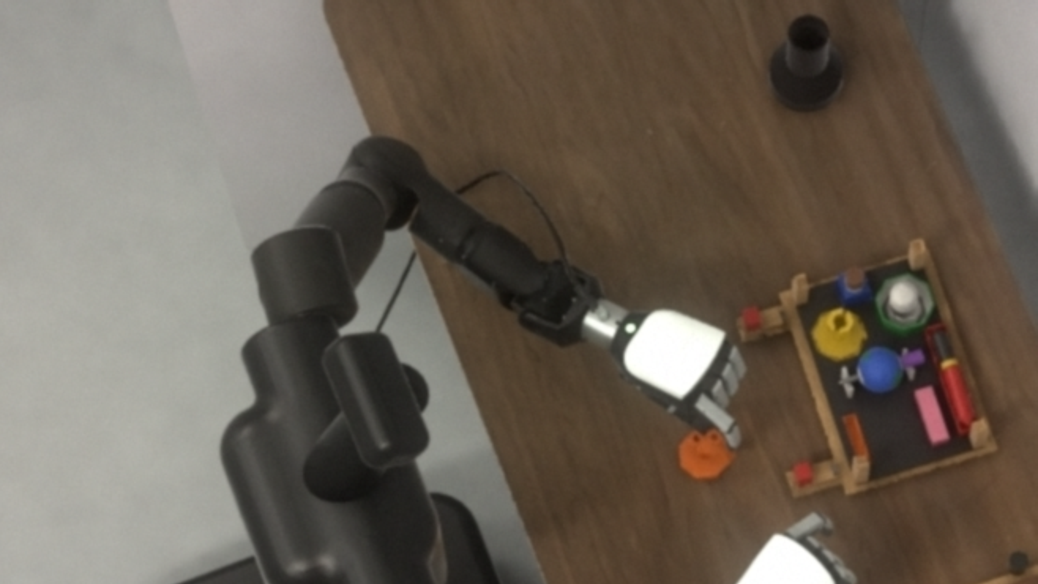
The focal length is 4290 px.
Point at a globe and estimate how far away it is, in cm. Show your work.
Position in the image: (876, 360)
Opposite edges: (880, 347), (880, 393)
Span in pixels = 393 − 347 = 46 px
Actual span ≈ 4.8 cm
Distance from the camera = focal length × actual span ÷ span in pixels = 4290 × 4.8 ÷ 46 = 447.7 cm
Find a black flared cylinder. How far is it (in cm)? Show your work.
Position in the image: (799, 86)
Opposite edges: (769, 63), (841, 63)
Span in pixels = 841 − 769 = 72 px
Actual span ≈ 7.8 cm
Distance from the camera = focal length × actual span ÷ span in pixels = 4290 × 7.8 ÷ 72 = 464.8 cm
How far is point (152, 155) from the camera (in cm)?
551.6
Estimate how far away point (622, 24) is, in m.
4.724
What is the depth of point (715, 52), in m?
4.708
